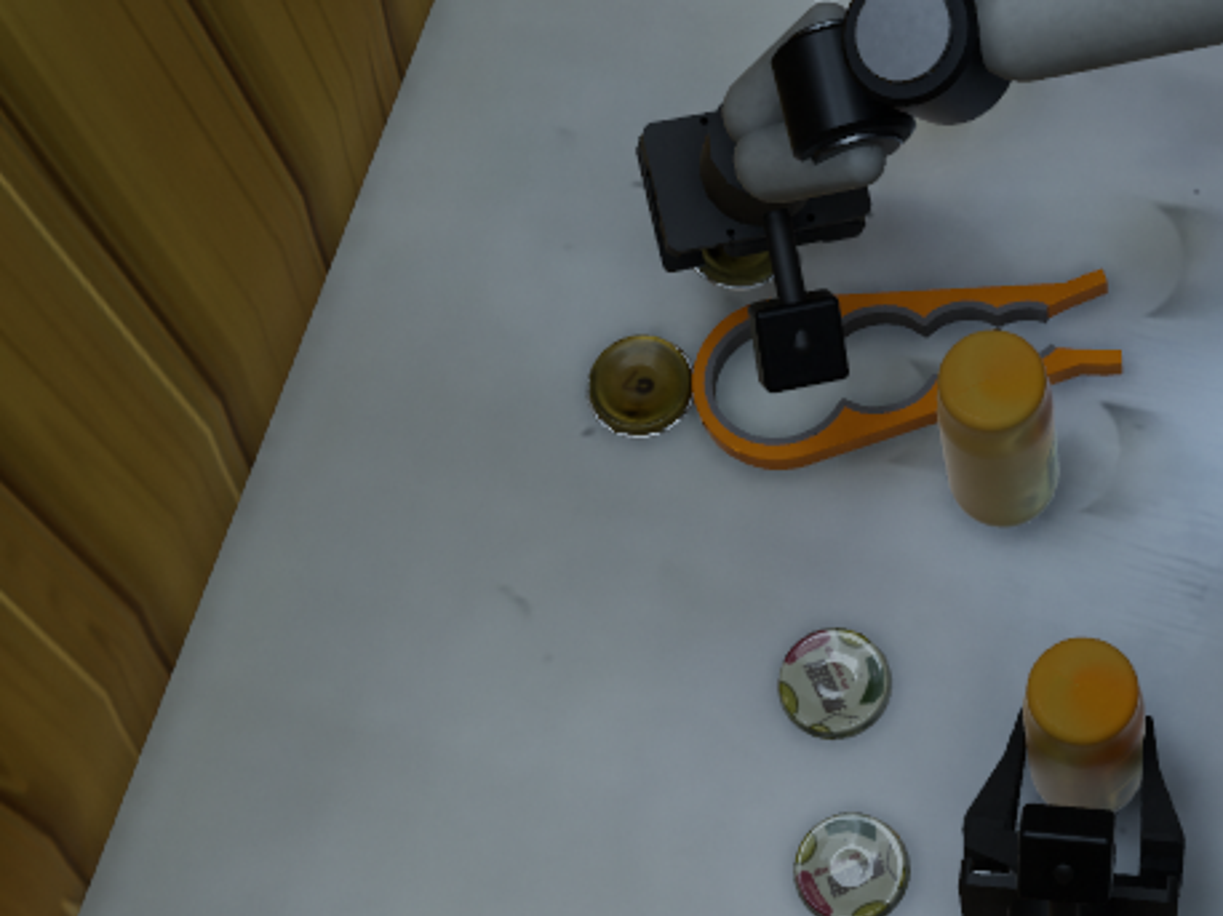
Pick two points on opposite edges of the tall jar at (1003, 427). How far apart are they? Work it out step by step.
Real span ≈ 5.6 cm
Edge pixels: (940, 433), (1054, 424)
Span in pixels = √((1054 - 940)² + (433 - 424)²) = 114 px
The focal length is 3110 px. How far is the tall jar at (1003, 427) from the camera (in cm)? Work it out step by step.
Depth = focal length × real span / span in pixels = 3110 × 5.6 / 114 = 152.8 cm
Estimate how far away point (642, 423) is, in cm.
162.9
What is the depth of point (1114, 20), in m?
1.31
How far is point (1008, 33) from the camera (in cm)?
133.2
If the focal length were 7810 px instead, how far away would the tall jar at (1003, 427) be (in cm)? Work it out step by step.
Depth = focal length × real span / span in pixels = 7810 × 5.6 / 114 = 383.6 cm
